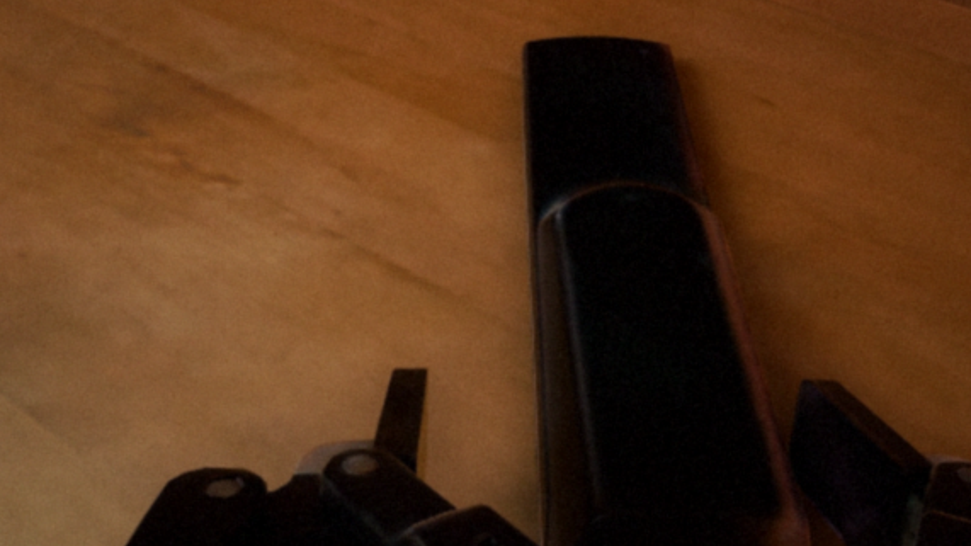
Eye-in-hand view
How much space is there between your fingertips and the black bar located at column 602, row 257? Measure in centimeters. 3.7 cm
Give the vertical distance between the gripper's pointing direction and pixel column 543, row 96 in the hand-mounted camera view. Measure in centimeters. up 5.8 cm
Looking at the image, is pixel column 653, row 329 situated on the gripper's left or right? right
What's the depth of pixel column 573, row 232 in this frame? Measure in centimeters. 19.5 cm
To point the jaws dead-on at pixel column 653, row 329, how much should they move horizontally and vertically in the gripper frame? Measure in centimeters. right 1.3 cm, then up 1.3 cm
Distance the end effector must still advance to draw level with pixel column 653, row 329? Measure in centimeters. 0.8 cm
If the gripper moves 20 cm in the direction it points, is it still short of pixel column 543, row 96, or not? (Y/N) N
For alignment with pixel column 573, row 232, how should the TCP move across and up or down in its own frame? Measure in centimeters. left 0.1 cm, then up 2.8 cm
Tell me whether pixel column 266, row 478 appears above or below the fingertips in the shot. below
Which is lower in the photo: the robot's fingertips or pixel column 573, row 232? the robot's fingertips
